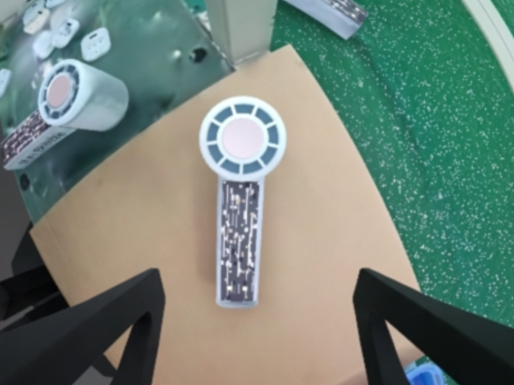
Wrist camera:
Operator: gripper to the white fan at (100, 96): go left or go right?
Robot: left
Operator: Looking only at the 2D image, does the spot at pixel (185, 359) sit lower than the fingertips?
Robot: yes
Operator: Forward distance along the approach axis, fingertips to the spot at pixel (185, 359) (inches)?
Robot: 3
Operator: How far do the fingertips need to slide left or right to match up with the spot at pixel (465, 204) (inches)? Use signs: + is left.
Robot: -9
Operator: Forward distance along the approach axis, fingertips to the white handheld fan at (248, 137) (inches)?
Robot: 4
